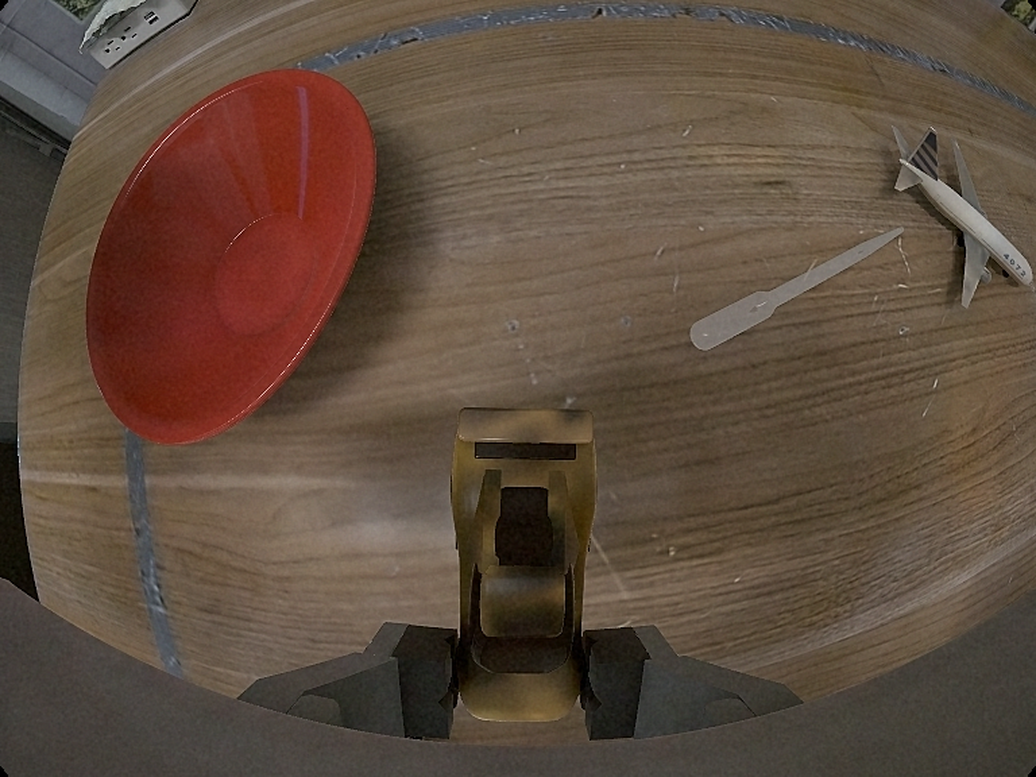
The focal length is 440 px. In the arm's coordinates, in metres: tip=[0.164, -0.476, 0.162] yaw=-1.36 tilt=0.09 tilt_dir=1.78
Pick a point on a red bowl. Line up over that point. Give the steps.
Red bowl: pixel (242, 266)
Where the gripper would land: (537, 552)
Gap right in the image ≈ -0.146 m
Gap up in the image ≈ 0.123 m
Image right, in the arm's axes = (cos(yaw), sin(yaw)) = (cos(-1.36), sin(-1.36)) = (0.209, -0.978)
Image up, in the arm's axes = (-sin(yaw), cos(yaw)) = (0.978, 0.209)
Move = gap right * image right + gap up * image up = -0.146 * (0.209, -0.978) + 0.123 * (0.978, 0.209) = (0.090, 0.168) m
Target = tip + move = (0.164, -0.476) + (0.090, 0.168) = (0.254, -0.308) m
Length of the move = sqrt(0.090^2 + 0.168^2) = 0.191 m
Already lined up (within 0.02 m)? 0.191 >= 0.02, so no
